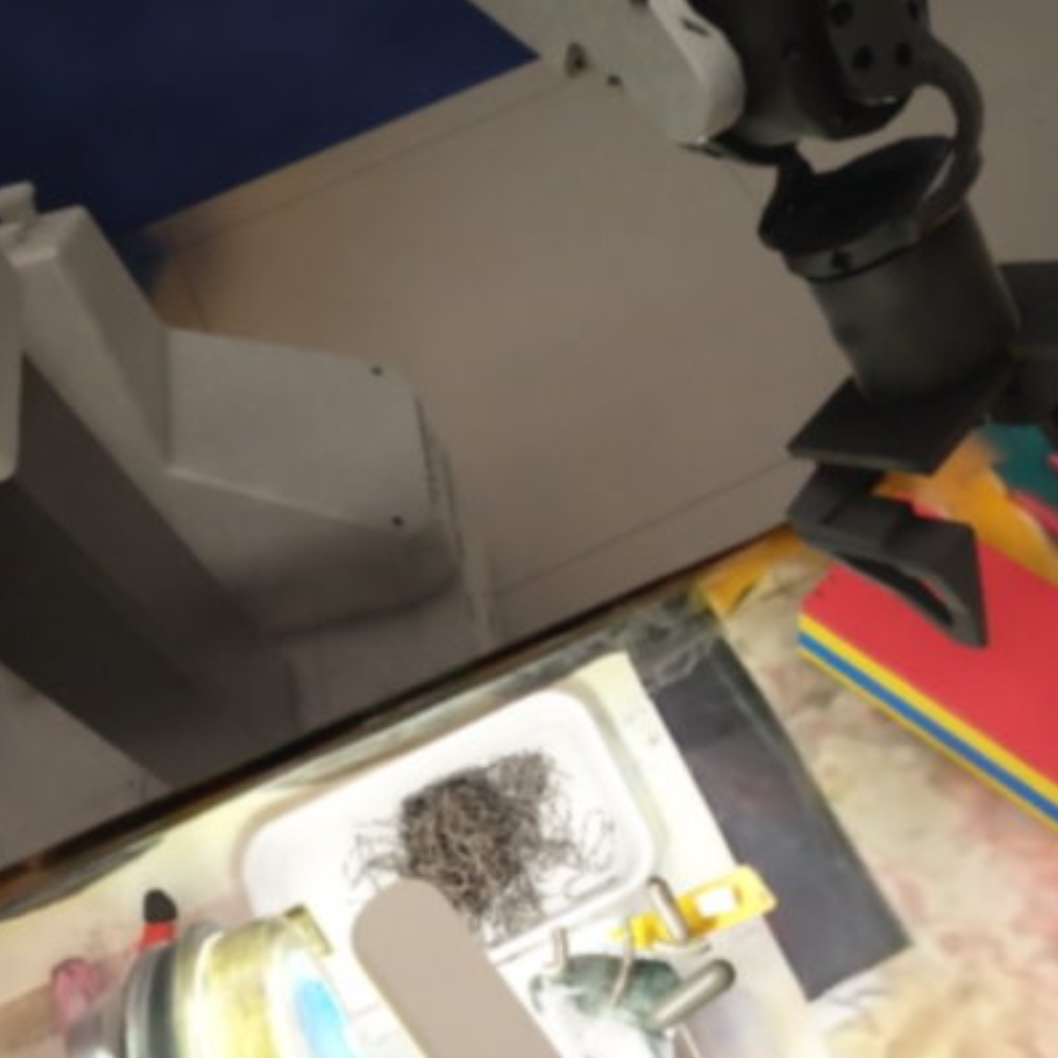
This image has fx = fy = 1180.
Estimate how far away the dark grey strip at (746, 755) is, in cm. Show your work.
Actual size ≈ 19.3 cm
Edge pixels: (671, 610), (861, 975)
Size in the image = √((861 - 671)² + (975 - 610)²) = 411 px
Depth = focal length × actual size / size in the image = 1180 × 19.3 / 411 = 55.4 cm
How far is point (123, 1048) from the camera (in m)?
0.328
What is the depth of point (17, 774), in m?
1.155
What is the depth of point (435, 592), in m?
1.176
